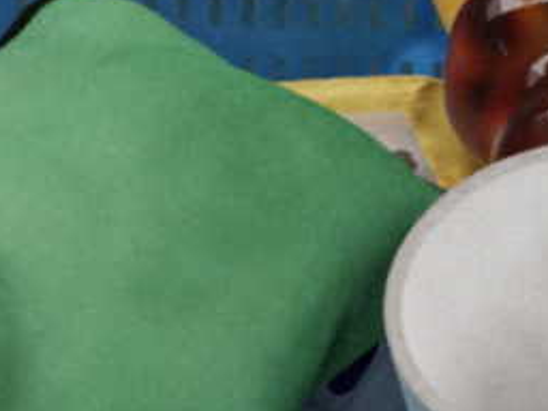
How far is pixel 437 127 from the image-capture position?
2.789 feet

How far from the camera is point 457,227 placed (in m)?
0.712

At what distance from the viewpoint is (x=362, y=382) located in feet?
2.413

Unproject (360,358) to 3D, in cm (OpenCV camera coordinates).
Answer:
(1.7, 3.0, 73.1)

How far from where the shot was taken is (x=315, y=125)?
28.61 inches

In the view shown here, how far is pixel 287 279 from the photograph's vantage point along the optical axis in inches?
28.11

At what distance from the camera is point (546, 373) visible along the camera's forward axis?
2.459 feet

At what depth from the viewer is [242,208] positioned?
0.722m

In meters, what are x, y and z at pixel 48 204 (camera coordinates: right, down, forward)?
(-0.044, 0.000, 0.733)

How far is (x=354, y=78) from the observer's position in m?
0.869

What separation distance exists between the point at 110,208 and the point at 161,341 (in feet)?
0.117

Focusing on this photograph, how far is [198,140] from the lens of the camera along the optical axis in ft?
2.411

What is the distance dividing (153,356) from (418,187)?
68mm

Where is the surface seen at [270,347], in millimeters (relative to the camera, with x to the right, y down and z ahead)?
(-1, 27, 705)
